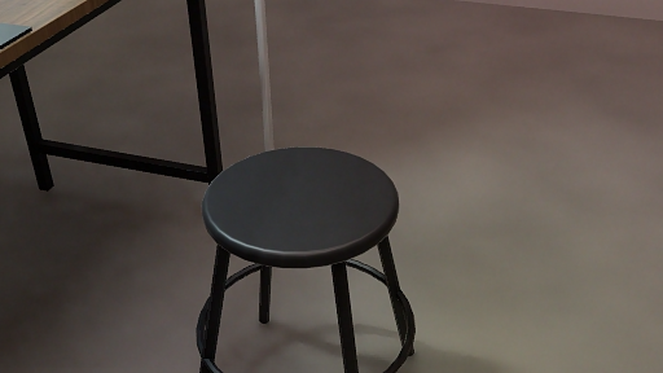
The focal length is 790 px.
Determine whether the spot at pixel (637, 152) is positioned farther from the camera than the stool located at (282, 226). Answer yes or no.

yes

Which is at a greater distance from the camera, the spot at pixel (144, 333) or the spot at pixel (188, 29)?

the spot at pixel (188, 29)

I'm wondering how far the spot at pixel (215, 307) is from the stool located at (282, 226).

0.7 feet

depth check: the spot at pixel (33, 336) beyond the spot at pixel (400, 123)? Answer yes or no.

no

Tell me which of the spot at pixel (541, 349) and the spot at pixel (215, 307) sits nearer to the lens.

the spot at pixel (215, 307)

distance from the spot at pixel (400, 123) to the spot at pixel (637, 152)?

2.3 feet

